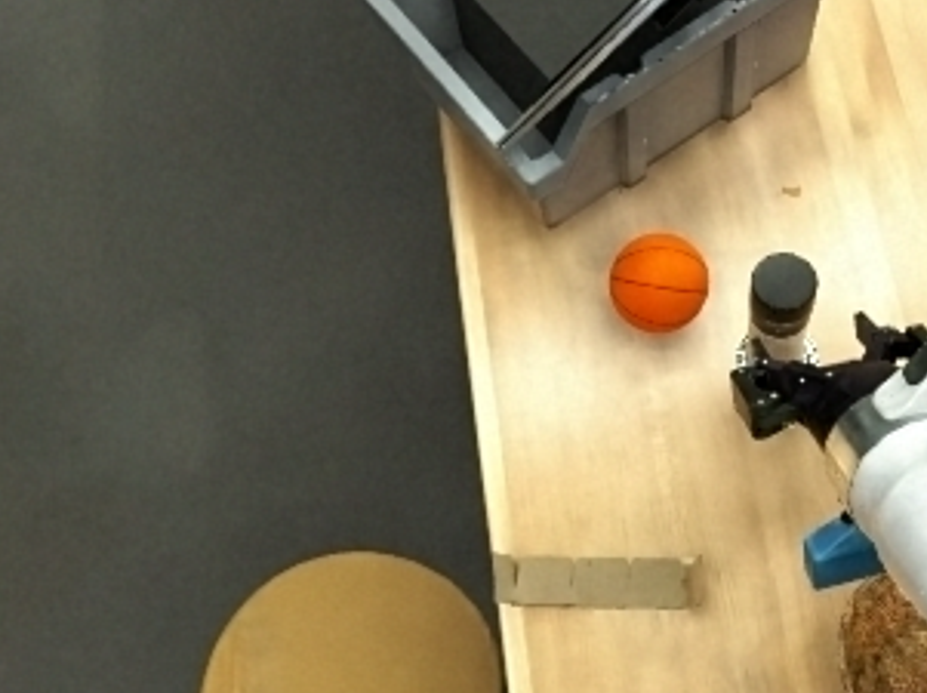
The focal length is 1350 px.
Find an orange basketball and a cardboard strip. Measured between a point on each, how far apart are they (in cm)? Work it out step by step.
Orange basketball: pixel (648, 278), depth ≈ 113.3 cm
Cardboard strip: pixel (586, 583), depth ≈ 112.0 cm
Gap across the image ≈ 26.1 cm
Depth gap = 113.3 − 112.0 = 1.3 cm
Distance = √(gap across the image² + depth gap²) = √(26.1² + 1.3²) = 26.1 cm
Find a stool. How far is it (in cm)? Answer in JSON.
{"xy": [352, 676], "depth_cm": 144.8}
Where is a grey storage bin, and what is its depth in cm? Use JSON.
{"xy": [694, 78], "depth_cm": 119.2}
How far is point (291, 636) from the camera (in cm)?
147.4
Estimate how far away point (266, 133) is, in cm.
261.7
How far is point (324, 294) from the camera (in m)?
2.457
